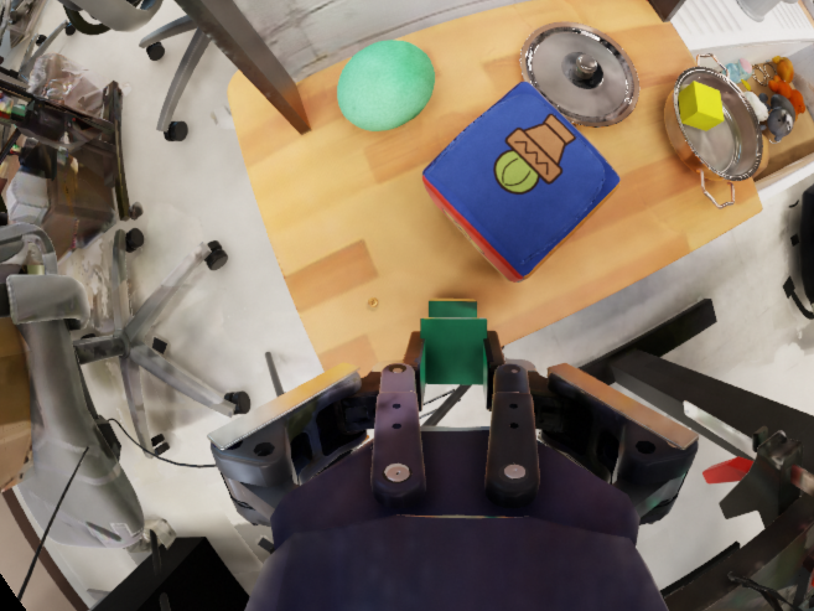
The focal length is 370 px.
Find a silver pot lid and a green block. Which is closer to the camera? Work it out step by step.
Silver pot lid: at (549, 56), depth ≈ 24.7 cm
Green block: at (450, 360), depth ≈ 15.9 cm
Depths: 15.9 < 24.7
Answer: green block
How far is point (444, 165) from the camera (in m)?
0.169
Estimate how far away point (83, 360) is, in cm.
52.6
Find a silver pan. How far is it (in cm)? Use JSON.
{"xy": [735, 150], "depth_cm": 25.1}
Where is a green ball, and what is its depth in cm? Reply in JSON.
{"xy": [388, 82], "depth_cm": 19.4}
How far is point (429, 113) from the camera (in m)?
0.250
